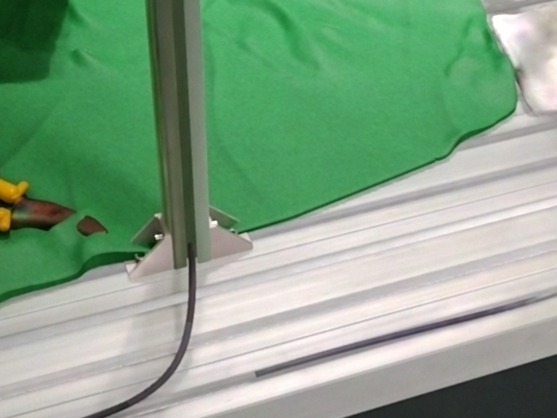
Is it the pliers near (6,191) or point (78,41) that's farther from the camera?
Point (78,41).
which one is more distant point (3,300) or point (29,62)
Point (29,62).
In the actual world, point (3,300) is how far from the pliers near (6,191)? (Unit: m)
0.102 m.
How far does the camera sit from point (317,100)? (Unit: m)
1.070 m.
Less than 0.6 m from the camera: is that where point (227,101) is? Answer yes or no.
No.
